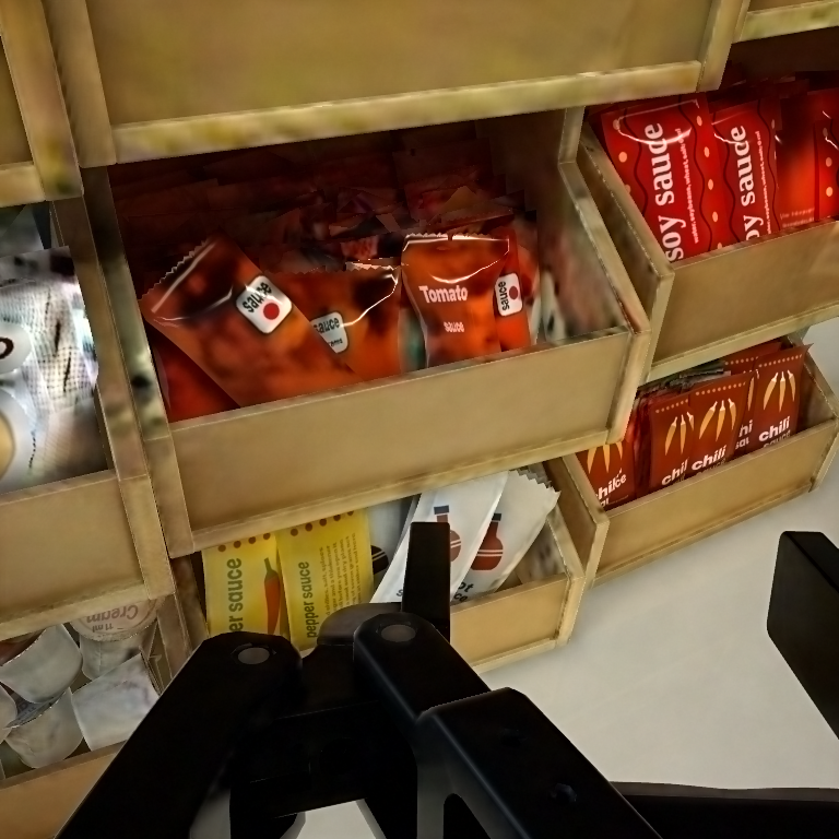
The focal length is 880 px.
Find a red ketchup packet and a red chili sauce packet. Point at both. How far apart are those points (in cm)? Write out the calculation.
Red ketchup packet: pixel (261, 366), depth ≈ 26.6 cm
Red chili sauce packet: pixel (628, 477), depth ≈ 44.0 cm
Difference in the image plane ≈ 15.9 cm
Depth difference = 44.0 − 26.6 = 17.4 cm
Total distance = √(difference in the image plane² + depth difference²) = √(15.9² + 17.4²) = 23.6 cm
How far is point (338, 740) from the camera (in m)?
0.115
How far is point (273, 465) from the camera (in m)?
0.266
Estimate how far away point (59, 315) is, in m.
0.228
